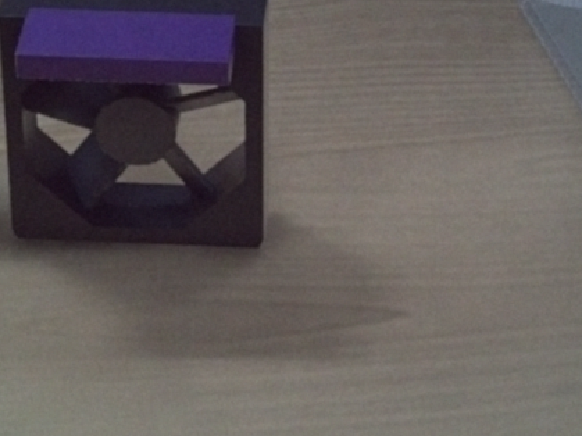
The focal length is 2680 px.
In this picture, how far from the camera is the fan at pixel (x=115, y=79) (millimeters)?
553 millimeters
what is distance of the spot at (x=125, y=300) to the camera
[millimeters]
579 millimeters
Now determine: the spot at (x=296, y=371) or the spot at (x=441, y=27), which is farther from the camera?
the spot at (x=441, y=27)
If I'm looking through this camera, how far away is the spot at (x=250, y=295) (millimeters)?
581 millimeters
What depth would a depth sensor at the camera report for the spot at (x=160, y=202) (millimeters)?
601 millimeters
Camera distance of the spot at (x=452, y=396) (millimeters)?
553 millimeters
What is the distance between the camera and the spot at (x=139, y=372) (millimeters)?
559 millimeters
